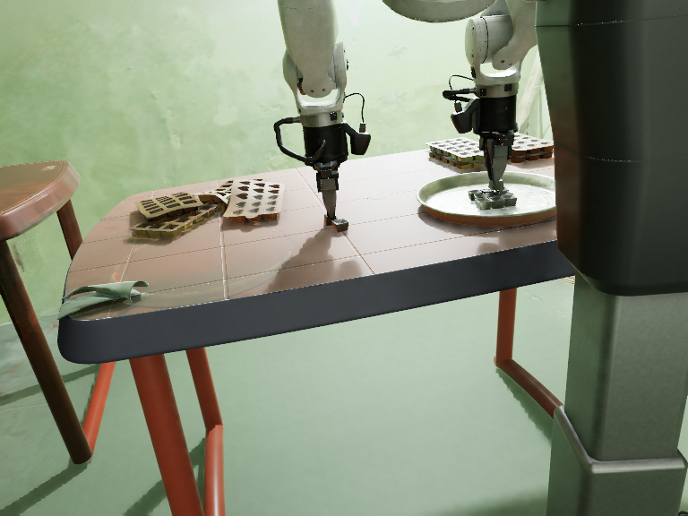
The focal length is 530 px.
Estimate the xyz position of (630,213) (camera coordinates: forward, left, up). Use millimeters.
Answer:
(478, -256, 40)

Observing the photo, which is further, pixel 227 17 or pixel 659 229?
pixel 227 17

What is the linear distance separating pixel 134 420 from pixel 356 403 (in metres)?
0.726

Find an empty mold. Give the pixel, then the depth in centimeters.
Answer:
[184,200], 112.3 centimeters

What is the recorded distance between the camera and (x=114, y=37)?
7.043 feet

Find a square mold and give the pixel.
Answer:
(466,146)

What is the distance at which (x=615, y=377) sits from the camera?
1.870ft

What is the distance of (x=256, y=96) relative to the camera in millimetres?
2379

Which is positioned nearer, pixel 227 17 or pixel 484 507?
pixel 484 507

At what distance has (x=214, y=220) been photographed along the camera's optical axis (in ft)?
3.583

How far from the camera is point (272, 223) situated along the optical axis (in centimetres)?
104.2

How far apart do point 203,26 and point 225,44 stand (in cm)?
10.7

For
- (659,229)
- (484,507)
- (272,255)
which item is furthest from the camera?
(484,507)

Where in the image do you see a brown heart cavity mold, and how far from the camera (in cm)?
[270, 196], 114.4 cm

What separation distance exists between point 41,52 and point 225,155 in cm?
80.6

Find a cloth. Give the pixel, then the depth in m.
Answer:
(79, 301), 0.768 m

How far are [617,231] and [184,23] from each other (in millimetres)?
2144

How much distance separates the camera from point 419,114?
2610 millimetres

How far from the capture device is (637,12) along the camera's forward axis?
0.402 meters

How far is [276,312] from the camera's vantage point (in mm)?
761

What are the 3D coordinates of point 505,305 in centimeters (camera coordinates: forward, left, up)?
(167.4, -50.6, -15.0)
